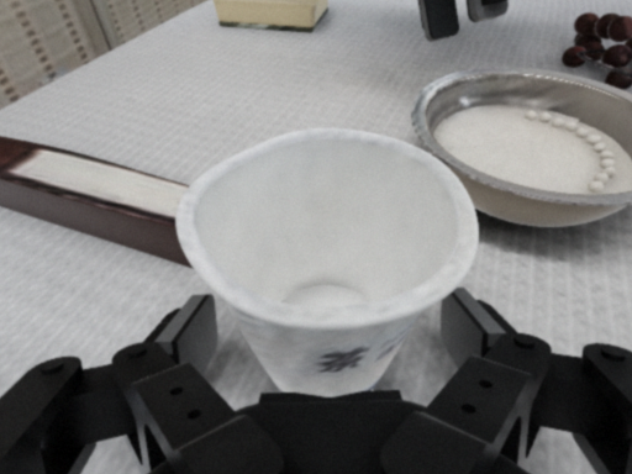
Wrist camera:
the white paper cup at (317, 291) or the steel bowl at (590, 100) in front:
The white paper cup.
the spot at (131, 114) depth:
30 cm.
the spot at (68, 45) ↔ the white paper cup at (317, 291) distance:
55 cm.
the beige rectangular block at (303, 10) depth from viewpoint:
40 cm.
